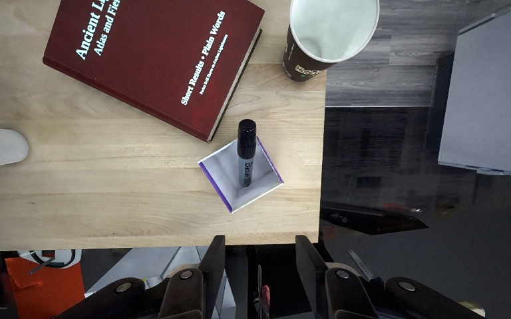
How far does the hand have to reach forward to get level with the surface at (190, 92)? Approximately 114 millimetres
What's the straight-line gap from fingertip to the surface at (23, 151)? Approximately 424 millimetres
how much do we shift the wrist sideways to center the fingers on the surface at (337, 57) 104 millimetres right
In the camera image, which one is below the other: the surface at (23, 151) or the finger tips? The finger tips
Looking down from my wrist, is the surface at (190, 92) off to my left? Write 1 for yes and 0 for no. 1
